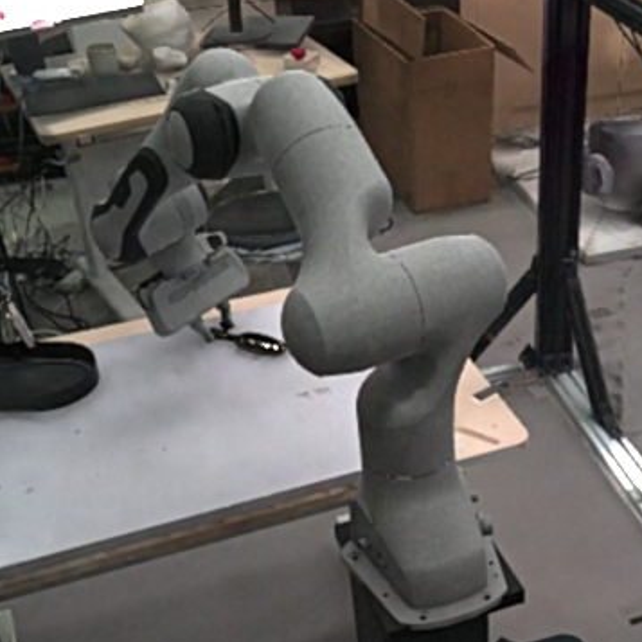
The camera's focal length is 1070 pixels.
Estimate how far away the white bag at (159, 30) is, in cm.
289.4
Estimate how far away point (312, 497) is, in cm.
146.8
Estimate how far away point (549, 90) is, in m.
2.365
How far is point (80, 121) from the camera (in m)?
2.612
